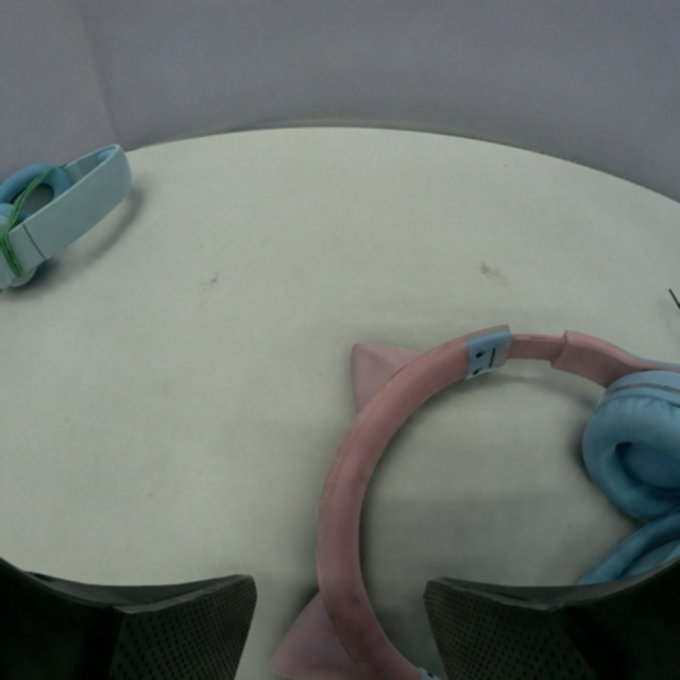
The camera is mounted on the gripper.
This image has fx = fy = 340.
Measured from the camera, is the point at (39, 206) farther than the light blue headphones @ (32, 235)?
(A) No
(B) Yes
(B)
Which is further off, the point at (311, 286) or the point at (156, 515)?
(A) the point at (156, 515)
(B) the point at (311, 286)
(B)
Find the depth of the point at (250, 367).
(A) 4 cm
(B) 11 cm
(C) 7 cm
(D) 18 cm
(D)
